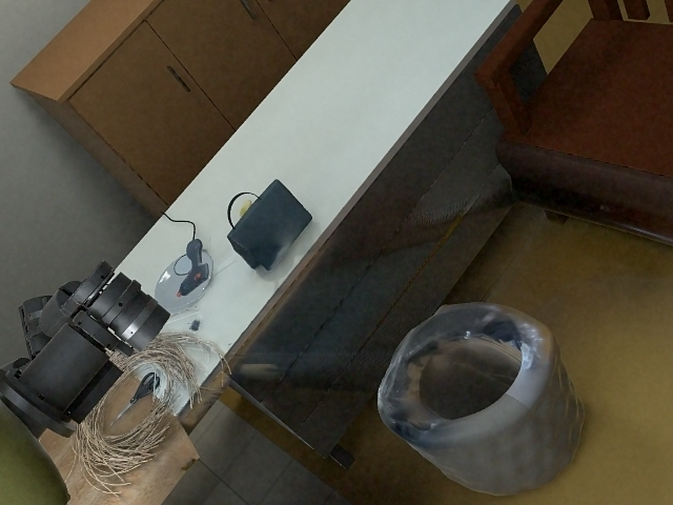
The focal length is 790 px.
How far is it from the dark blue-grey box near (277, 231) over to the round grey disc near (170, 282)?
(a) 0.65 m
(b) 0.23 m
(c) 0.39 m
(c)
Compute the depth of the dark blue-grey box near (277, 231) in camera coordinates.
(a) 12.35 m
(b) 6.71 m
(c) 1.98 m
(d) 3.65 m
(c)
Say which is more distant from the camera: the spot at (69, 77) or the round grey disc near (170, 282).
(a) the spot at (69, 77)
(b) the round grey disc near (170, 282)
(a)
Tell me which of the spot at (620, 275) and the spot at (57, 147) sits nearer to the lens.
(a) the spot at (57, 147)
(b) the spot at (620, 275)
(b)
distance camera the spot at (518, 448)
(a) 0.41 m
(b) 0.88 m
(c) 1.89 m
(c)
